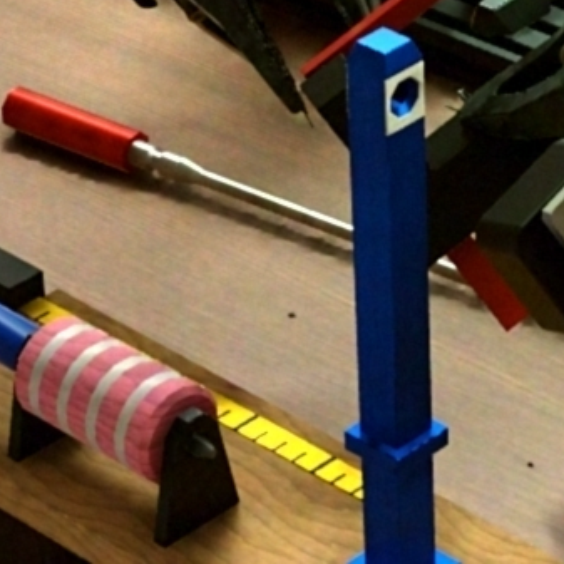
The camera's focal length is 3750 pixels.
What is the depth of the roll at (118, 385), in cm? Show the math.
Real size ~ 3.0 cm
Opposite edges: (85, 444), (138, 352)
Apparent size = sqrt((138 - 85)**2 + (444 - 352)**2) = 106 px
Distance = focal length * real size / apparent size = 3750 * 3.0 / 106 = 106.1 cm
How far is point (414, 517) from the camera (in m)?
1.011
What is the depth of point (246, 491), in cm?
107.6
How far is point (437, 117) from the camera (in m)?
1.478
